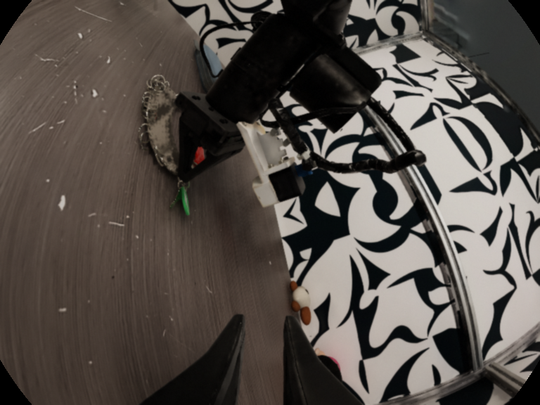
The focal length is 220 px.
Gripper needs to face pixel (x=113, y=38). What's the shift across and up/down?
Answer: Left by 242 mm, up by 254 mm.
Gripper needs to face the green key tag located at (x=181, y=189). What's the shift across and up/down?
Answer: Left by 112 mm, up by 17 mm.
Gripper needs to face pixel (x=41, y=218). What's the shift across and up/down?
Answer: Left by 165 mm, up by 45 mm.
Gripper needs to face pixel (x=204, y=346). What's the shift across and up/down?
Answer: Left by 72 mm, down by 128 mm.
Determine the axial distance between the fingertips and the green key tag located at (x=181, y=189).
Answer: ~170 mm.
